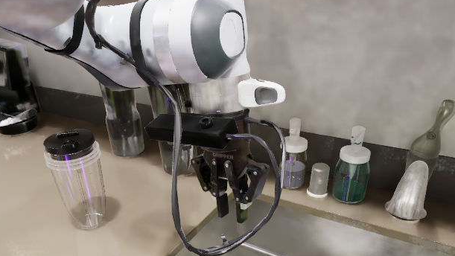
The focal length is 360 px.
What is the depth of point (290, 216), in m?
0.856
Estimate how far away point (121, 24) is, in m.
0.395
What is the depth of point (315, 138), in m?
0.876
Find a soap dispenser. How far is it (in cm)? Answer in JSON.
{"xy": [354, 181], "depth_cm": 75.9}
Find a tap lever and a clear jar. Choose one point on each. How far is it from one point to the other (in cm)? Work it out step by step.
Tap lever: at (427, 146), depth ≈ 64.5 cm
Clear jar: at (82, 198), depth ≈ 71.4 cm
Gap across the image ≈ 64.4 cm
Depth gap = 71.4 − 64.5 = 6.9 cm
Straight-line distance = √(gap across the image² + depth gap²) = √(64.4² + 6.9²) = 64.8 cm
